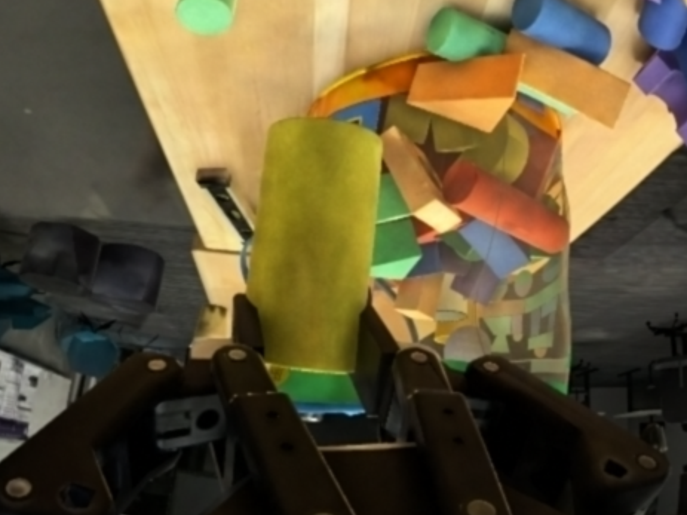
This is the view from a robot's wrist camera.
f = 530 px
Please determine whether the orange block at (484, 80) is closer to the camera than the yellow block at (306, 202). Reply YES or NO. NO.
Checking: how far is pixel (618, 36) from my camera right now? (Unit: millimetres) The depth is 385 mm.
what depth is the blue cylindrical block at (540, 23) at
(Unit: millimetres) Its depth is about 337 mm.
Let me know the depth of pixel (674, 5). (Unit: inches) The camera is 11.8 in from pixel (674, 5).
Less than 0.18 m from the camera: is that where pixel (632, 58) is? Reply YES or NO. NO.
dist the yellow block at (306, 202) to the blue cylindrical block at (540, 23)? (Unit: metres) Just about 0.284 m.
